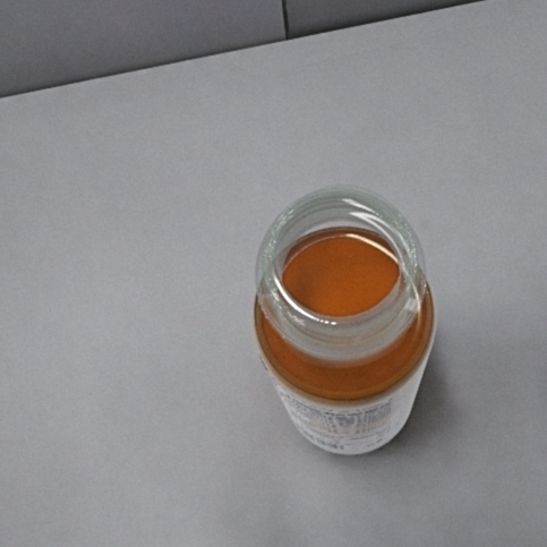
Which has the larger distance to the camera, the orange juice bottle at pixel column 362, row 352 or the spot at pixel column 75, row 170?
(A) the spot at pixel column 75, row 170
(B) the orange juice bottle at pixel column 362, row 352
A
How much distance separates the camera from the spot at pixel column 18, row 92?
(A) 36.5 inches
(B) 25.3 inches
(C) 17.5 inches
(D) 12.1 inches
C
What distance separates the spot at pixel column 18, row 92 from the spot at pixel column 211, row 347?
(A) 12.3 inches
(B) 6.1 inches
B
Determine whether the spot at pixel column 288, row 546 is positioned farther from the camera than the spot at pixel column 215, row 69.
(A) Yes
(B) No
B
